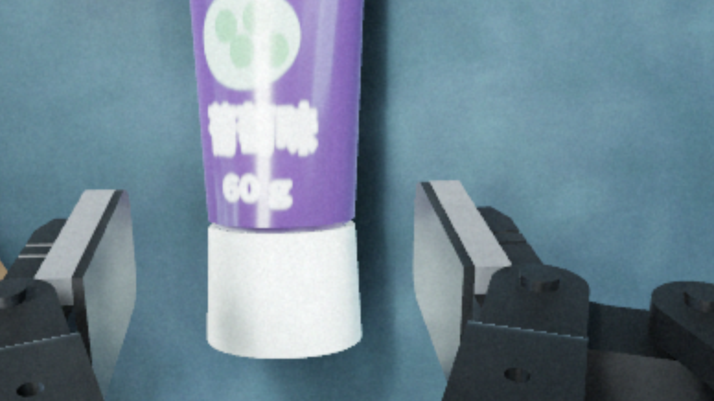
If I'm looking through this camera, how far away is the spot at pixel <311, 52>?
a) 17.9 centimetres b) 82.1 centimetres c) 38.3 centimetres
a
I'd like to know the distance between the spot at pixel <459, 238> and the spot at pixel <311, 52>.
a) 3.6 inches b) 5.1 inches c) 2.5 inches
c
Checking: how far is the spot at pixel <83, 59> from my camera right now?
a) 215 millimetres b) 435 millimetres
a
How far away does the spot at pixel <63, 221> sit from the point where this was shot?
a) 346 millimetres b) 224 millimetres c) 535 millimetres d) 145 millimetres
d
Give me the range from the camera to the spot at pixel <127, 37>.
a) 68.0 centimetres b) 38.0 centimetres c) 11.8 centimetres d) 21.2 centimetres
d
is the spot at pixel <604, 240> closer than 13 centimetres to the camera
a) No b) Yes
a
